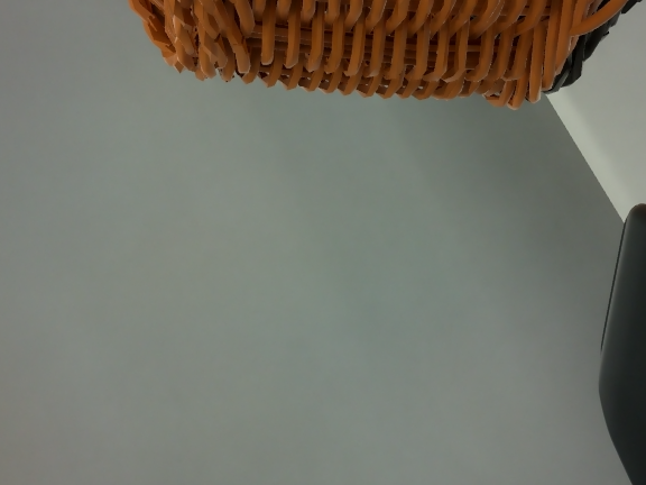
the depth at the spot at pixel column 262, row 360, in centimetres?
Answer:
39.3
Is the spot at pixel column 464, row 118 at less than 20 cm from the camera? Answer yes or no.
Answer:
no
what is distance of the spot at pixel column 378, row 66 to the camera
Use centimetres.
Answer:
21.6
Find the depth of the spot at pixel column 383, row 53. Use centimetres.
Answer:
21.2
Does the spot at pixel column 321, row 378 lie beyond 90 cm of the camera? Answer yes or no.
Answer:
no
What's the camera's distance to the spot at pixel column 458, row 409, in centimetres?
Answer:
39.2
